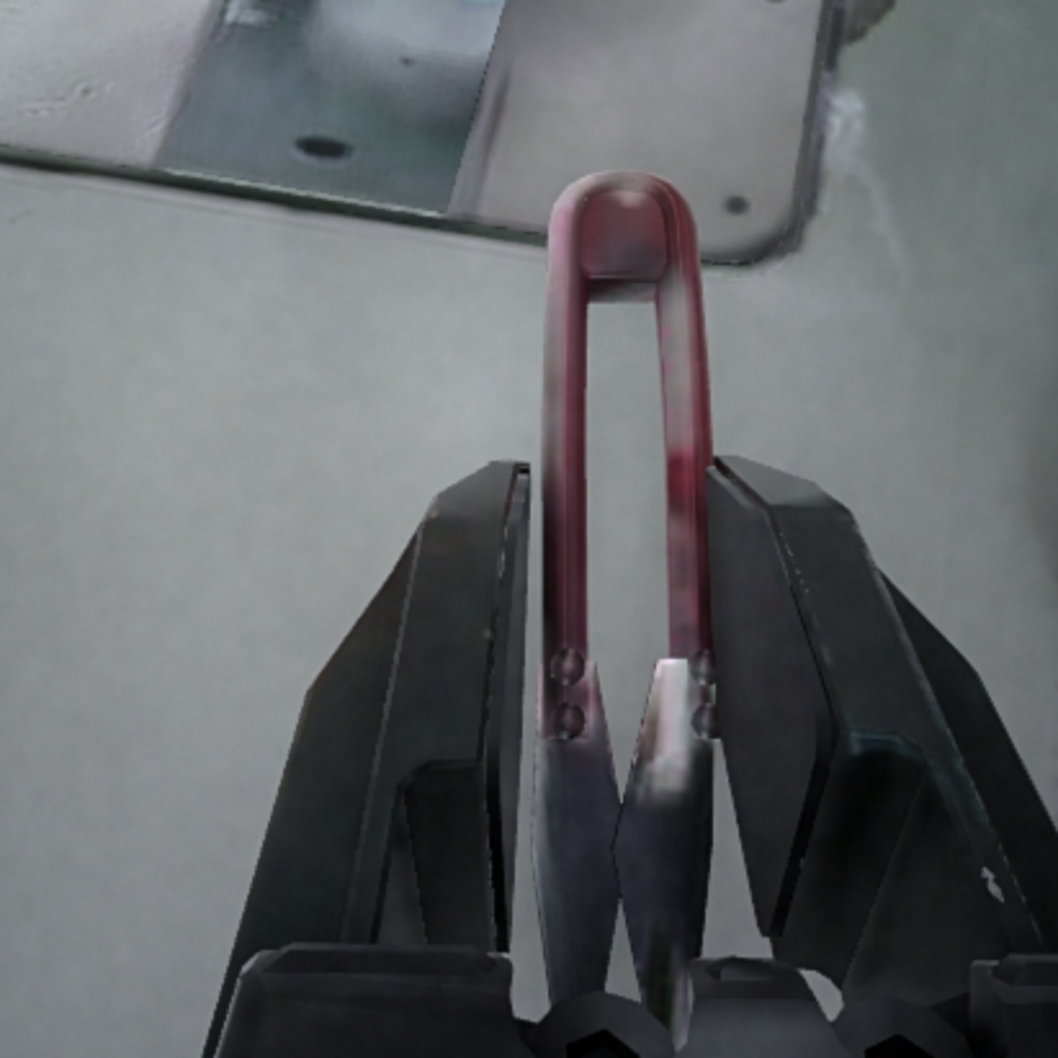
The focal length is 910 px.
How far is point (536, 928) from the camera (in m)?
0.137
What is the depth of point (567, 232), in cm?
11.2
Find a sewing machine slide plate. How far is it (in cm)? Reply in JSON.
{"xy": [274, 73], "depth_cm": 18.3}
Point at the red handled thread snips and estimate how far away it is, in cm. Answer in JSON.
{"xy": [593, 868], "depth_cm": 9.3}
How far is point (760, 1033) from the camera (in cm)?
2.9
